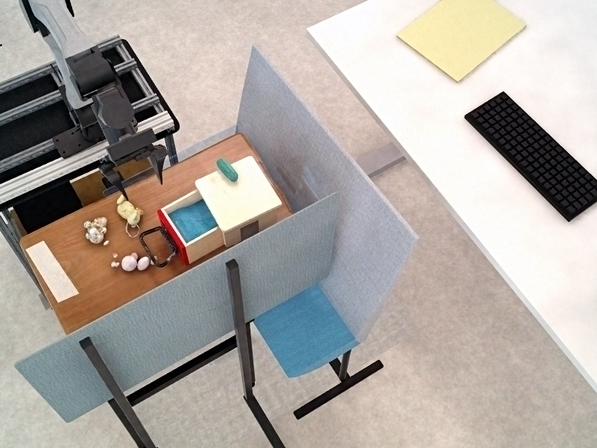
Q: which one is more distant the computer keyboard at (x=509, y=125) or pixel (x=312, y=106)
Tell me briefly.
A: Pixel (x=312, y=106) is the more distant one.
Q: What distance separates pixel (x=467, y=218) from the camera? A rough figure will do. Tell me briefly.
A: About 1.8m from the camera.
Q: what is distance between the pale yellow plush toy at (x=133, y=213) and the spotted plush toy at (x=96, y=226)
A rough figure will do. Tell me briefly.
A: It's about 0.1m.
